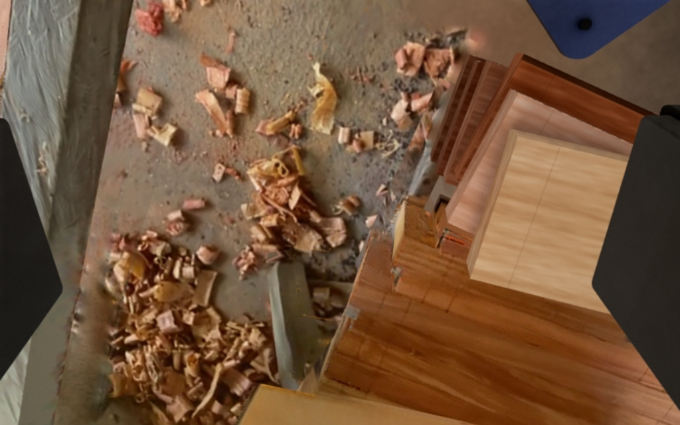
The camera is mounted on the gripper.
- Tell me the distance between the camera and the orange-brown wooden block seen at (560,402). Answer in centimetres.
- The camera is 35.0 cm from the orange-brown wooden block seen at (560,402).
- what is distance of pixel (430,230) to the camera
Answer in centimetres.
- I'd estimate 35.7 cm.
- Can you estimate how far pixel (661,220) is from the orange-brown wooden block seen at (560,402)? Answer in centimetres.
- Around 33.5 cm.
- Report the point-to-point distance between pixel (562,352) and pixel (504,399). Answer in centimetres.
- 5.3 cm
